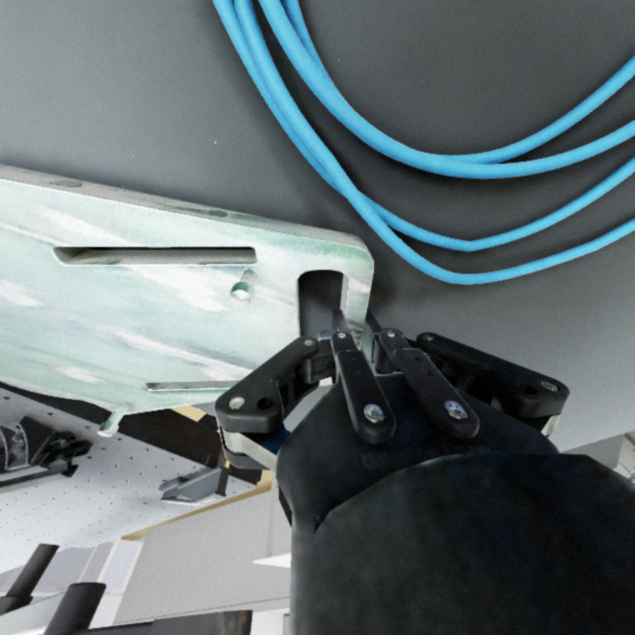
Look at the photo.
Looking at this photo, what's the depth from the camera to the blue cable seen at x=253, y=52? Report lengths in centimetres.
9.1 centimeters

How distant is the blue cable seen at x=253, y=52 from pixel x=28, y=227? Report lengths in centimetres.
12.8 centimeters

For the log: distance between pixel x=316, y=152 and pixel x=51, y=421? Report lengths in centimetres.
31.0 centimeters

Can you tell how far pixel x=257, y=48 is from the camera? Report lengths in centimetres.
8.9 centimeters

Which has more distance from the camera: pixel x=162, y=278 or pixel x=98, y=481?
Pixel x=98, y=481

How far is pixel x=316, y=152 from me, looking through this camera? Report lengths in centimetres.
10.7 centimeters

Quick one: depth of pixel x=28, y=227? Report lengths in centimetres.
11.1 centimeters

